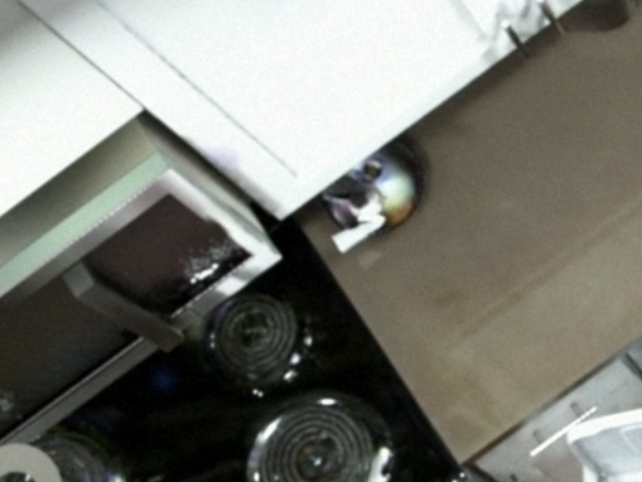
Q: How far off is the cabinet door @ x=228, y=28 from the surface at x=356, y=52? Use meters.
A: 0.28 meters
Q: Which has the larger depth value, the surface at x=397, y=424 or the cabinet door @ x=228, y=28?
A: the surface at x=397, y=424
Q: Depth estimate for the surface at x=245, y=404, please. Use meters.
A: 3.68 meters
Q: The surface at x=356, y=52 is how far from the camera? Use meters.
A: 2.99 meters
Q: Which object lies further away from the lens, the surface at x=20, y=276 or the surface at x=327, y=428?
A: the surface at x=327, y=428
